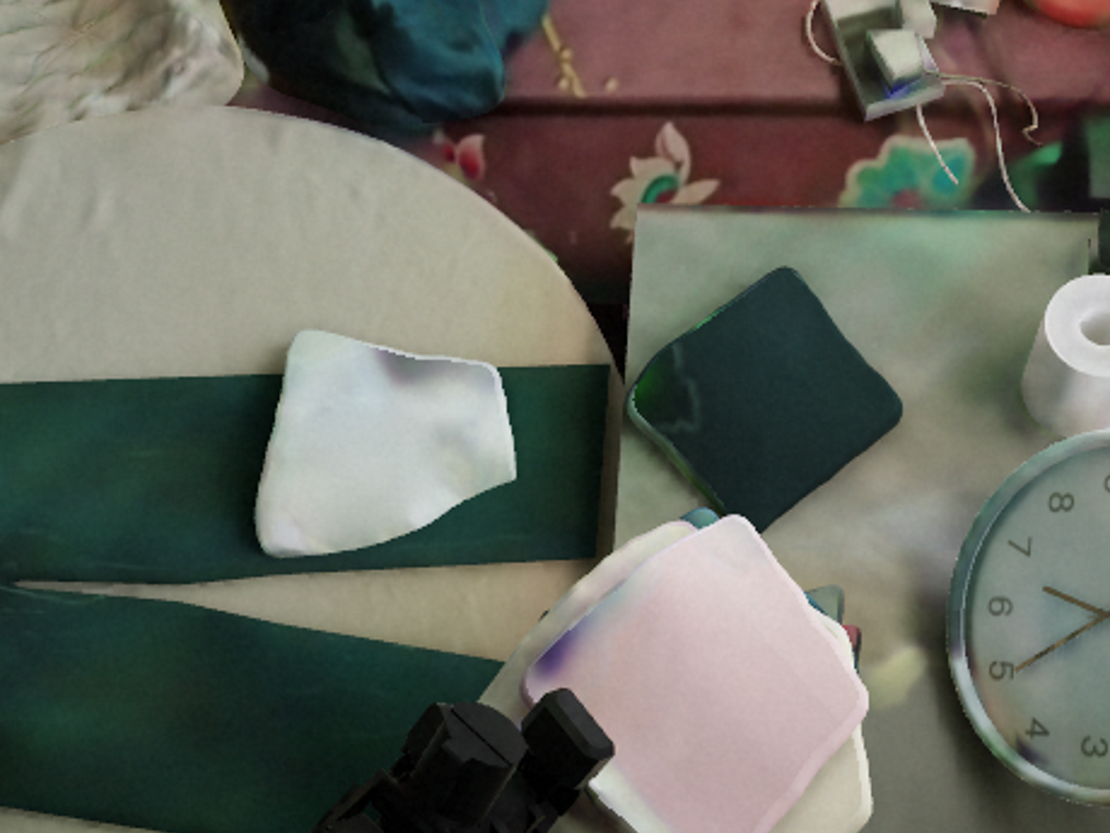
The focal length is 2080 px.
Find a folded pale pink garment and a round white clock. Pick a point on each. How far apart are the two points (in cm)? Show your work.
Folded pale pink garment: at (725, 747), depth: about 154.6 cm
Round white clock: at (1075, 624), depth: about 172.7 cm
Difference in the image plane: about 32.0 cm
Depth difference = 172.7 - 154.6 = 18.1 cm
Distance = sqrt(difference in the image plane^2 + depth difference^2) = sqrt(32.0^2 + 18.1^2) = 36.8 cm
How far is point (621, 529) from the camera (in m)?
1.89
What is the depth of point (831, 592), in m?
1.74
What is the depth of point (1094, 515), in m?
1.73
